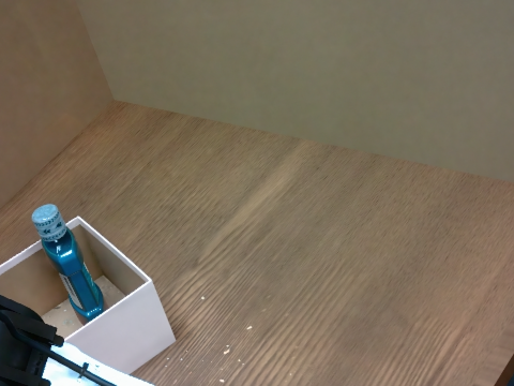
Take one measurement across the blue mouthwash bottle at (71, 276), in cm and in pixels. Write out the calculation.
Physical size ~ 3.2 cm
Edge pixels: (63, 281), (87, 269)
Size in the image = sqrt((87 - 63)**2 + (281 - 269)**2) = 27 px
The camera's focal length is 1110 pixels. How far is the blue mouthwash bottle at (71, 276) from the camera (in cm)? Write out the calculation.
Distance from the camera = focal length * physical size / size in the image = 1110 * 3.2 / 27 = 131.6 cm
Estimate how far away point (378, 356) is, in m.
1.226
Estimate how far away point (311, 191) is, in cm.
148.1
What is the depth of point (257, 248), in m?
1.420
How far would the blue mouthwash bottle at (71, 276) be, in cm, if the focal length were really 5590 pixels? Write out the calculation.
Distance from the camera = focal length * physical size / size in the image = 5590 * 3.2 / 27 = 662.5 cm
